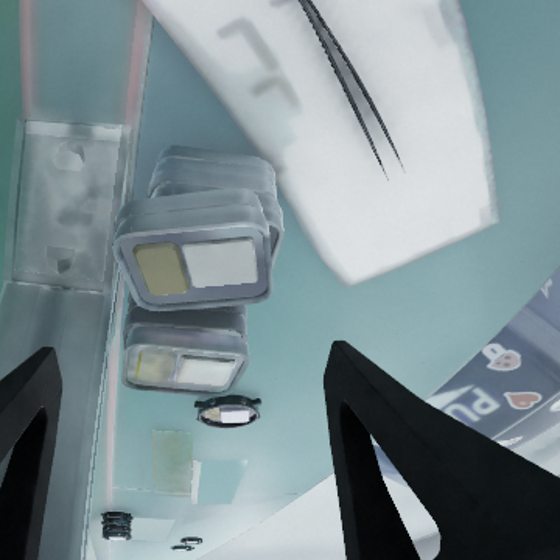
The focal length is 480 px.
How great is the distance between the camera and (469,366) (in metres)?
0.452

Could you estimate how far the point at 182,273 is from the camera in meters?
0.138

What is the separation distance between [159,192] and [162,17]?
0.054 m

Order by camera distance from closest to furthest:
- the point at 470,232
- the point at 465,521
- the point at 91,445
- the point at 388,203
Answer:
the point at 465,521 → the point at 91,445 → the point at 388,203 → the point at 470,232

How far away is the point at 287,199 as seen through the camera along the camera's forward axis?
0.611 ft

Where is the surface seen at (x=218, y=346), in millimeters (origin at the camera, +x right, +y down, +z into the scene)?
(-21, 23, 161)

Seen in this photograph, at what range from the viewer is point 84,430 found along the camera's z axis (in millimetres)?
128

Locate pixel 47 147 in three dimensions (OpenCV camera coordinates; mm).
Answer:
(-80, -46, 147)

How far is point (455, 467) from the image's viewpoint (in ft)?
0.207

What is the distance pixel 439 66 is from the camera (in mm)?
148

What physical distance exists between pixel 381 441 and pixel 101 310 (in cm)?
10.9

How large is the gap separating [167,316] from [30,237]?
0.187 ft

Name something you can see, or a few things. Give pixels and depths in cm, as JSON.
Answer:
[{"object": "metal post bracket", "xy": [63, 199], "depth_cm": 15.2}, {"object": "black tweezers", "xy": [315, 27], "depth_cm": 12.5}, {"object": "grey rounded rectangular case", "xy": [151, 266], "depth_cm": 13.4}]

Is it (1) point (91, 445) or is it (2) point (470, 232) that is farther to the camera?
(2) point (470, 232)

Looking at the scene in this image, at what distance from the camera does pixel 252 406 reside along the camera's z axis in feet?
1.051

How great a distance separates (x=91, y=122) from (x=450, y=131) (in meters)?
0.133

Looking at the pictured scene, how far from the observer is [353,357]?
4.07 inches
